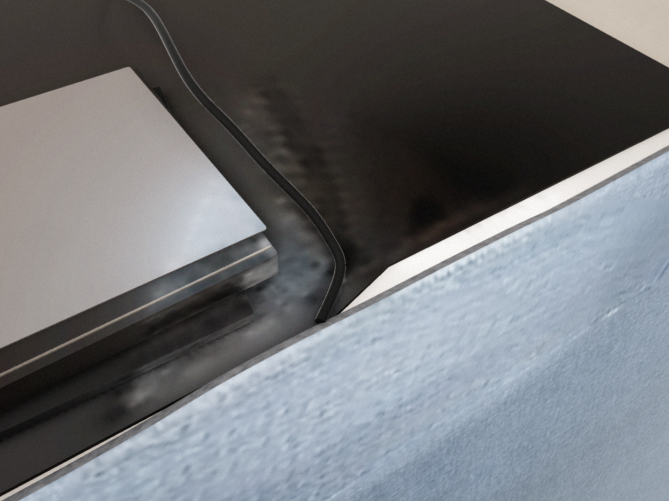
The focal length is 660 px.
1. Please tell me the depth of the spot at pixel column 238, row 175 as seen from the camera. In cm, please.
~27.5 centimeters.
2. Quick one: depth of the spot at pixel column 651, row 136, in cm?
~30.0 centimeters.
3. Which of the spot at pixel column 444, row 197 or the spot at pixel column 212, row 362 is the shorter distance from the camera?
The spot at pixel column 212, row 362.
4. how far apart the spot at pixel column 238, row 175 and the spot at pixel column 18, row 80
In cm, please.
~12.8 centimeters.
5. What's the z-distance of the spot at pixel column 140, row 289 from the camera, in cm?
~21.6 centimeters.
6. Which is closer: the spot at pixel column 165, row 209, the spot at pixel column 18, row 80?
The spot at pixel column 165, row 209.
